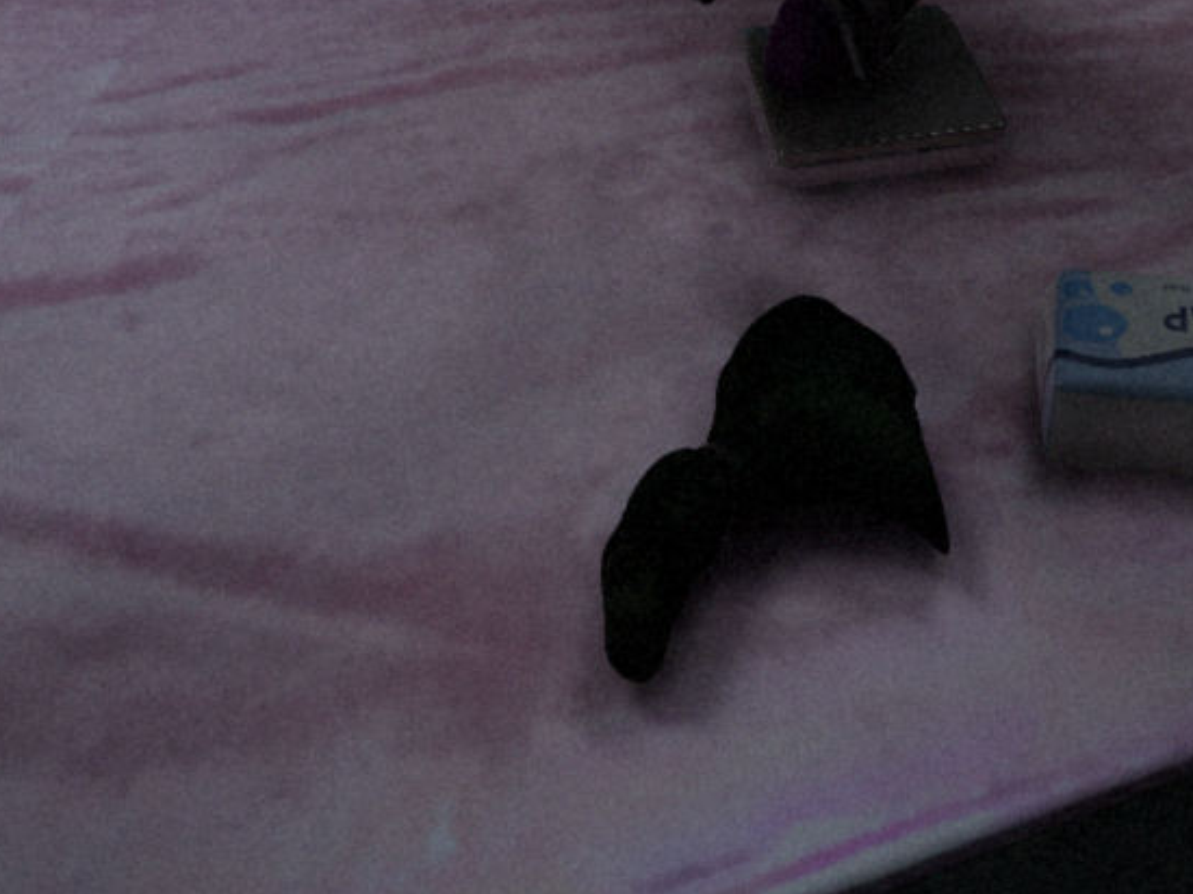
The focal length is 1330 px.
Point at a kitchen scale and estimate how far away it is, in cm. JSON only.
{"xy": [883, 116], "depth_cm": 57.6}
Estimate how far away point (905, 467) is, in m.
0.42
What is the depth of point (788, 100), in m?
0.59
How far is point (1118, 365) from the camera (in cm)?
44.6
